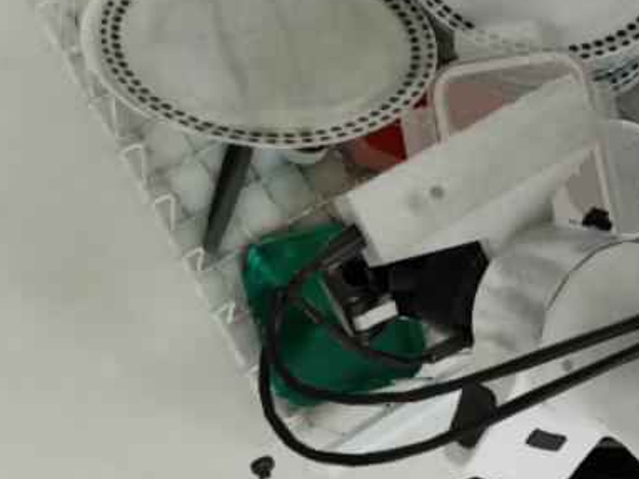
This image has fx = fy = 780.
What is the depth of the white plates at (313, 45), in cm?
60.0
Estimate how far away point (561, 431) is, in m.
0.366
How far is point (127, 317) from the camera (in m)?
0.627
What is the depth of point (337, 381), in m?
0.611
